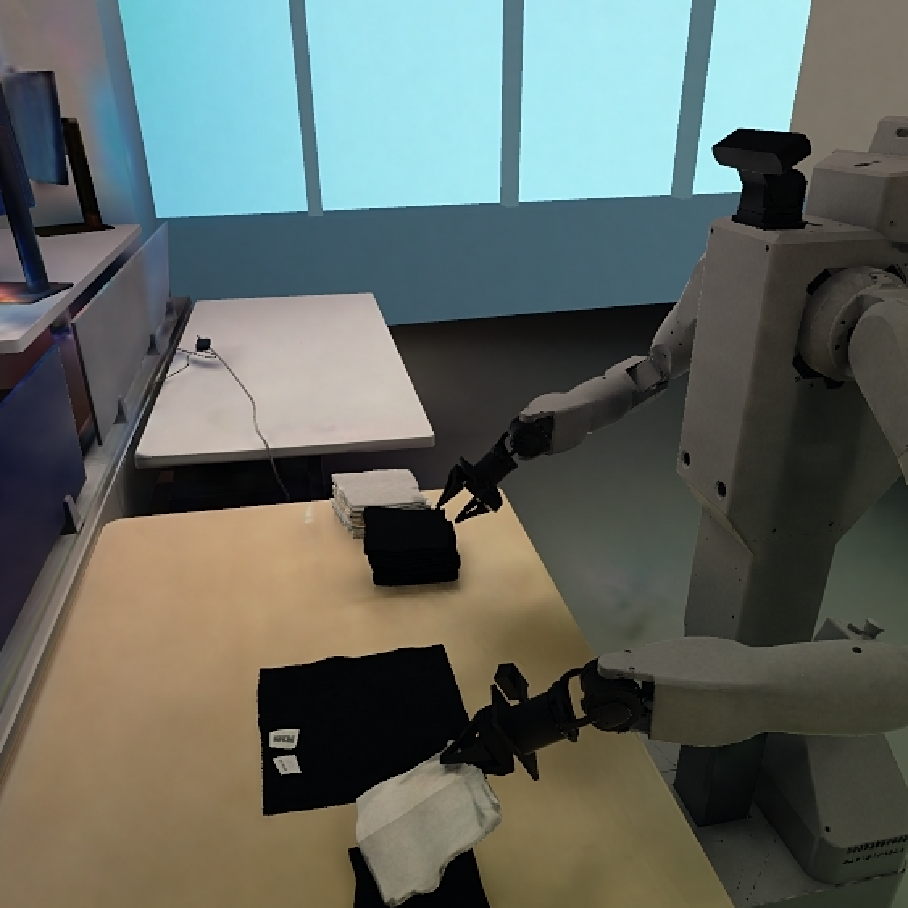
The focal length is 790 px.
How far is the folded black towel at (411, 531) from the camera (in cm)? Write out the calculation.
Real size ≈ 16.4 cm
Endpoints: (364, 531), (448, 531)
Size in the image = 448 − 364 = 84 px
Depth = focal length × real size / size in the image = 790 × 16.4 / 84 = 154.2 cm
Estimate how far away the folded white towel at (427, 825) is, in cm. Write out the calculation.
Real size ≈ 16.6 cm
Endpoints: (364, 859), (493, 790)
Size in the image = √((493 − 364)² + (859 − 790)²) = 146 px
Depth = focal length × real size / size in the image = 790 × 16.6 / 146 = 89.8 cm
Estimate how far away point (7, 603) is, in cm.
126.9
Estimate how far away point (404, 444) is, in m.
2.085
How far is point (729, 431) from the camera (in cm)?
120.8
